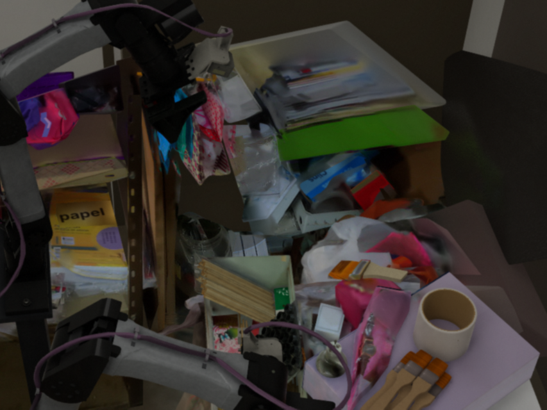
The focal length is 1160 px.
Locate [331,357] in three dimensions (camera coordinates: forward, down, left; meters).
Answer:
(1.694, 0.222, -0.085)

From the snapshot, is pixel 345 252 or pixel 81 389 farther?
pixel 345 252

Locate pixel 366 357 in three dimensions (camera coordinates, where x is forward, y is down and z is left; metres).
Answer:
(1.723, 0.226, -0.138)

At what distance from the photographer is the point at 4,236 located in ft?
6.954

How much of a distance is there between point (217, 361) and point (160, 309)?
1556 millimetres

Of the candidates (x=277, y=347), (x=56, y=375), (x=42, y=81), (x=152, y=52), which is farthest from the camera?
(x=42, y=81)

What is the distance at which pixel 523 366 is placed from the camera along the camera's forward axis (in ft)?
5.736

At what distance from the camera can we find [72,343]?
1.455 metres

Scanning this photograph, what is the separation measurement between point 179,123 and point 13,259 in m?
0.397

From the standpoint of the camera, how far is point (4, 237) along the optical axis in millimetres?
2118

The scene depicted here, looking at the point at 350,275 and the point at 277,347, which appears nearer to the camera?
the point at 277,347

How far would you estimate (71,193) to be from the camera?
9.632ft

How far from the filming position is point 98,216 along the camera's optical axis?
2.908m

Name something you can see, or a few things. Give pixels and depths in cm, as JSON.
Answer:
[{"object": "small paint brush", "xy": [420, 383], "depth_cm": 169.0}, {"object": "orange paint brush", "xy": [354, 270], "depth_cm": 189.4}, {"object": "pink pouch", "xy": [383, 319], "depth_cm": 177.3}, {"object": "tape roll", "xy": [447, 349], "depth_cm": 171.6}]

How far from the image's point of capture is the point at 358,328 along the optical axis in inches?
69.72

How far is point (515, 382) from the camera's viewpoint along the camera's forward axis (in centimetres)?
177.3

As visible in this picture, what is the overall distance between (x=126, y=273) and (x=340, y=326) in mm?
1022

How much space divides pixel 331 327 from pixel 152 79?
0.495 metres
